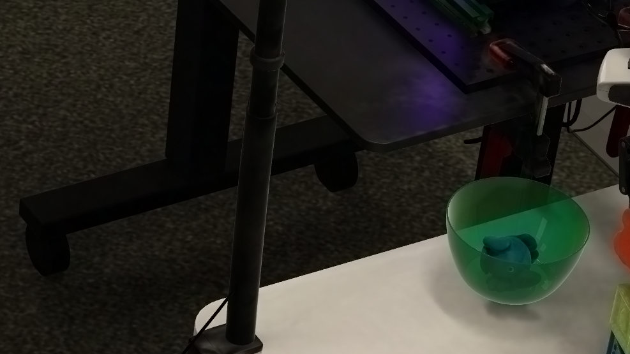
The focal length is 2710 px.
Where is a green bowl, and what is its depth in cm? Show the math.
Position in the image: (567, 233)
Edges: (448, 240), (587, 240)
Size in pixels = 587 − 448 = 139 px
Physical size ≈ 14.9 cm
Distance = focal length × physical size ÷ size in pixels = 2710 × 14.9 ÷ 139 = 290.5 cm
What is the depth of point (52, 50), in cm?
421.1
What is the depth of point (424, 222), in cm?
399.7
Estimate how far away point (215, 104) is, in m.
3.751
